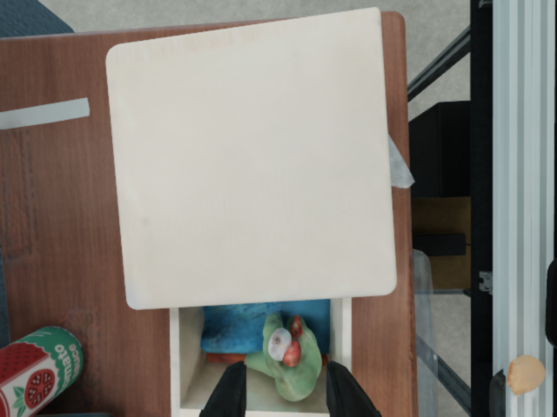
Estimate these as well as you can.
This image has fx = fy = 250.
Find the distance between the green plush toy at <297, 344> and the camera. Reply in plain English.
Answer:
The distance from the camera to the green plush toy at <297, 344> is 15.7cm.
Please verify whether the lens is less than 31cm from the surface at <129, 160>. (Y/N)
Answer:
Y
What's the camera depth reading for the surface at <403, 136>? Reply in plain English.
Answer:
Measured from the camera, the surface at <403, 136> is 23.2cm away.
